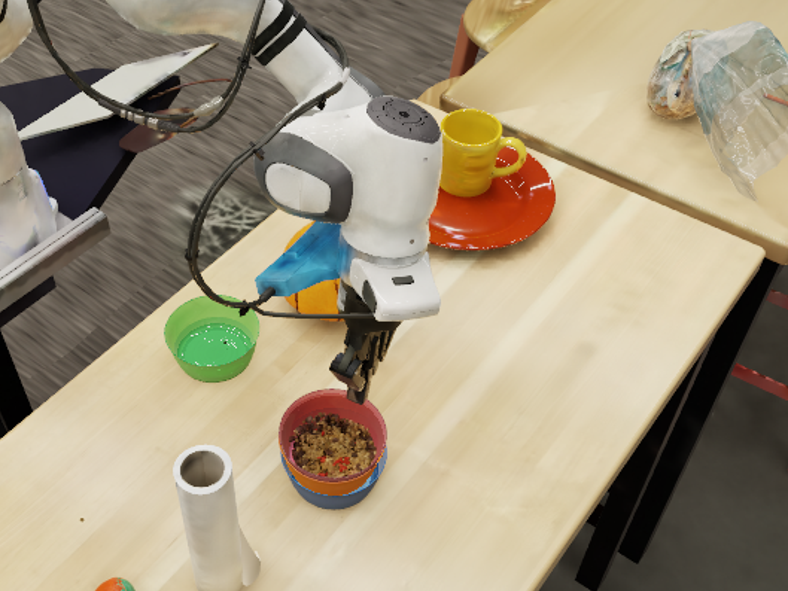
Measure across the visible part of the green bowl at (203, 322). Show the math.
Physical size ≈ 12.0 cm
Edge pixels: (165, 327), (253, 353)
Apparent size = √((253 - 165)² + (353 - 327)²) = 92 px
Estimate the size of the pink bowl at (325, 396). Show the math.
Physical size ≈ 11.9 cm
Edge pixels: (278, 435), (386, 435)
Apparent size = 386 - 278 = 108 px
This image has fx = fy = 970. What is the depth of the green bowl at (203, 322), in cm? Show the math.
Distance = focal length · physical size / apparent size = 970 · 12.0 / 92 = 126.5 cm
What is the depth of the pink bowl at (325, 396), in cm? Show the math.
Distance = focal length · physical size / apparent size = 970 · 11.9 / 108 = 106.9 cm
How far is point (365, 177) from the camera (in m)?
0.883
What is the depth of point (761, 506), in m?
2.160
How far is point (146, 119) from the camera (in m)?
0.974
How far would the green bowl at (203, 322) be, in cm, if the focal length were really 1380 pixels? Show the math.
Distance = focal length · physical size / apparent size = 1380 · 12.0 / 92 = 180.0 cm
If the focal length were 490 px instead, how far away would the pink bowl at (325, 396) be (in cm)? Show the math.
Distance = focal length · physical size / apparent size = 490 · 11.9 / 108 = 54.0 cm
